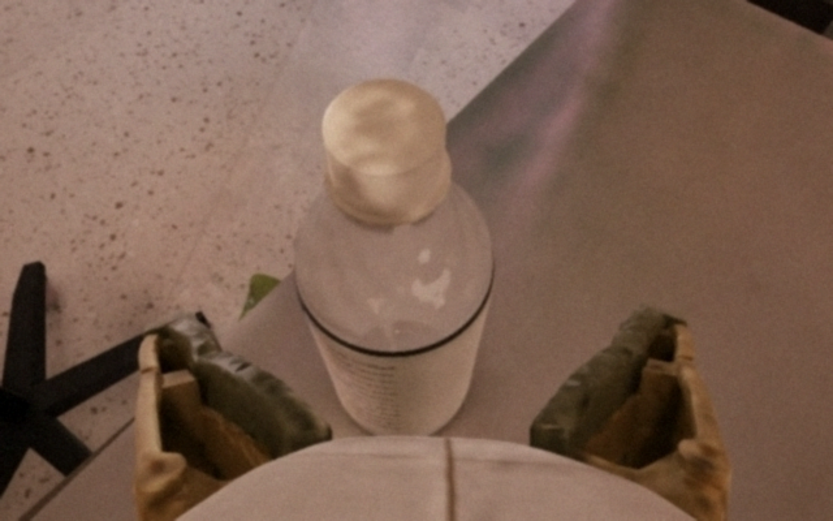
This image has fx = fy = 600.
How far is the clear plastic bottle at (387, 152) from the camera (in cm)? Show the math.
Actual size ≈ 3.5 cm
Edge pixels: (385, 78), (389, 226)
Apparent size = sqrt((389 - 385)^2 + (226 - 78)^2) = 148 px
Distance from the camera = focal length * actual size / apparent size = 600 * 3.5 / 148 = 14.2 cm
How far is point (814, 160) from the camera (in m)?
0.38
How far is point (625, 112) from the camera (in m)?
0.40
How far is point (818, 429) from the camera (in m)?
0.30
